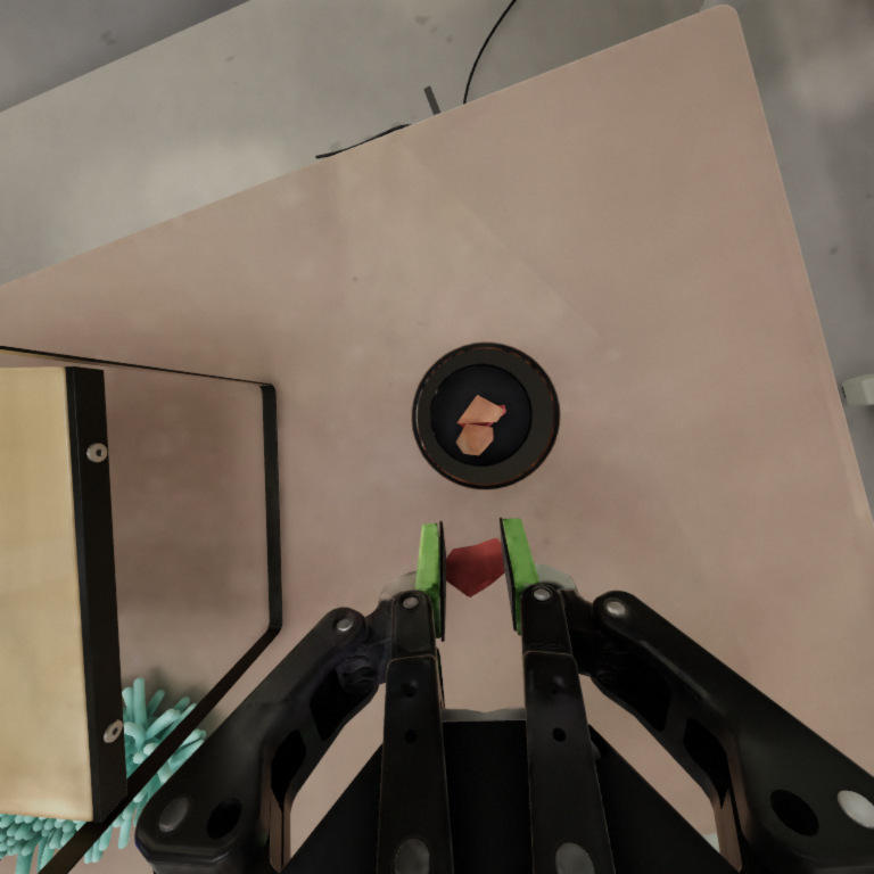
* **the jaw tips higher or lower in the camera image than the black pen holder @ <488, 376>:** Lower.
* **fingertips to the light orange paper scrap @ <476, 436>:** 14.3 cm.
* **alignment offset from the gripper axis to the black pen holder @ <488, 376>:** Right by 1.7 cm; up by 3.1 cm.
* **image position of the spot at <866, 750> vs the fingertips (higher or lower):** Lower.
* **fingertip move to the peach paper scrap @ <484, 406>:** Right by 1.4 cm; up by 1.1 cm; forward by 15.1 cm.
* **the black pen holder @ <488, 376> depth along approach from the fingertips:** 16.5 cm.
